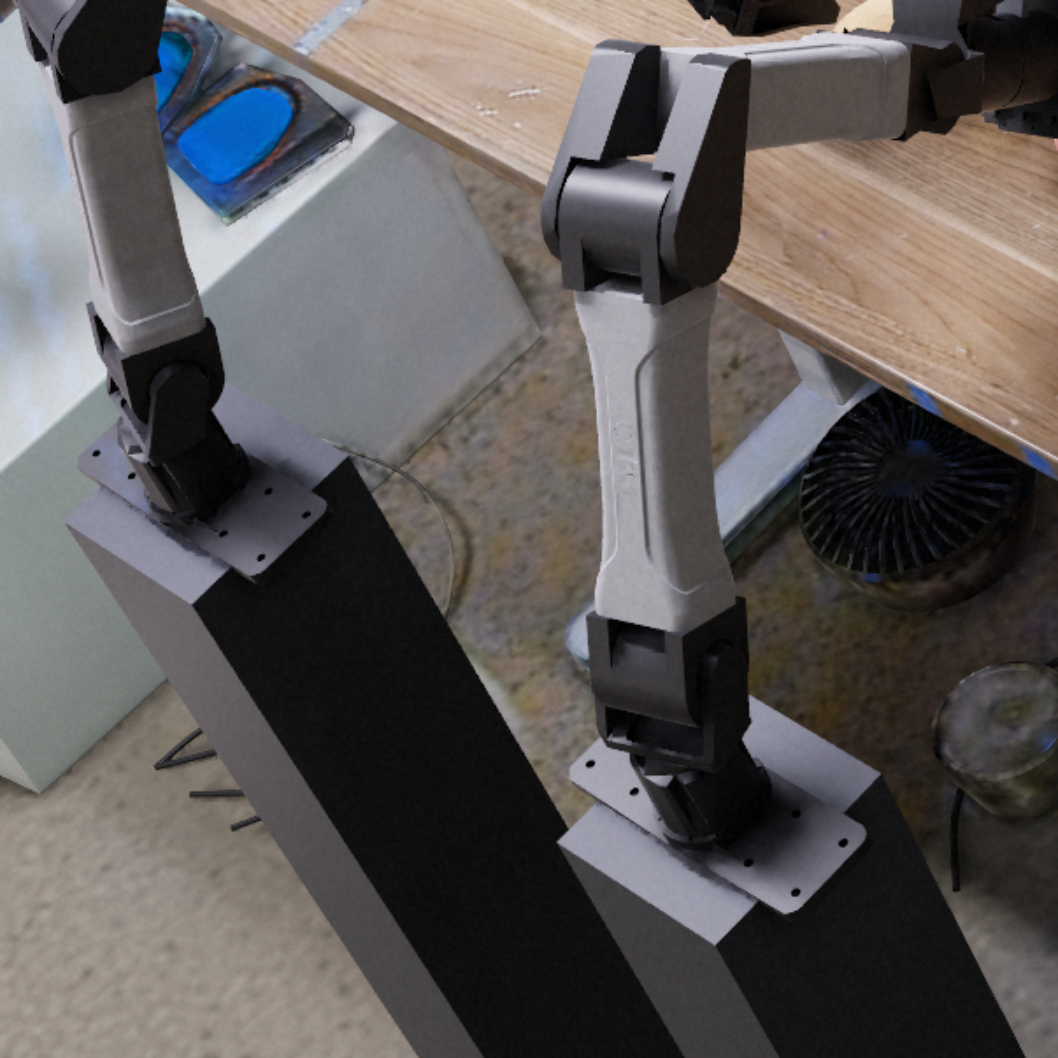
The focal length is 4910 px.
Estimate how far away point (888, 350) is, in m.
3.031
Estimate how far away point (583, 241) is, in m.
2.653
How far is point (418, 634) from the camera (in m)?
3.227
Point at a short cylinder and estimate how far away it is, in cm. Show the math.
Pixel: (1007, 739)
Edge pixels: (977, 670), (1047, 810)
Apparent size = sqrt((1047 - 977)^2 + (810 - 670)^2) = 157 px
Physical size: about 12.6 cm
Depth = focal length * physical size / apparent size = 4910 * 12.6 / 157 = 394.1 cm
